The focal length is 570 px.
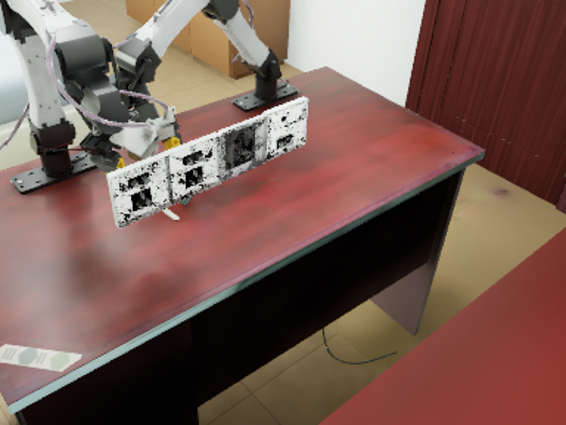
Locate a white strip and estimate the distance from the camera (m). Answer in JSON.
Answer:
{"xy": [59, 359], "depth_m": 0.928}

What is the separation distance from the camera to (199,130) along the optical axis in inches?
59.13

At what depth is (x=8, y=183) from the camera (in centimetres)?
128.9

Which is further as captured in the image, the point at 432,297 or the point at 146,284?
the point at 432,297

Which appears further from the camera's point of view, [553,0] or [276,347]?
[553,0]

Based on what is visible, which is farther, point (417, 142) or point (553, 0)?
point (553, 0)

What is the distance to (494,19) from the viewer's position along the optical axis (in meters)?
2.441

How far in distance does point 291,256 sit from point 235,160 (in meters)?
0.327

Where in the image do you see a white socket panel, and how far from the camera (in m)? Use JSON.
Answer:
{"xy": [258, 140], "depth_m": 0.905}

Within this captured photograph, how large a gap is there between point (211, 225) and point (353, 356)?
89.0 centimetres

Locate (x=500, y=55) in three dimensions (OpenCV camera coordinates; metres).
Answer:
(0.938, -0.677, 2.483)

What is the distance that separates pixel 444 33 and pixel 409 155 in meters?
1.434

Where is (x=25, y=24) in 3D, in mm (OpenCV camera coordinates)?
(-477, -349, 1063)

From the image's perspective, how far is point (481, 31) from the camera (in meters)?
2.508

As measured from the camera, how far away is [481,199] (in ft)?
8.462

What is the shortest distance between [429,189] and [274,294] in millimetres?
522

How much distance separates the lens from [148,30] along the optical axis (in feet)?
4.023

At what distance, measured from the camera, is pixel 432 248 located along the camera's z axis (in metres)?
1.724

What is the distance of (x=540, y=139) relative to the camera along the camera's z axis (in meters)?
2.493
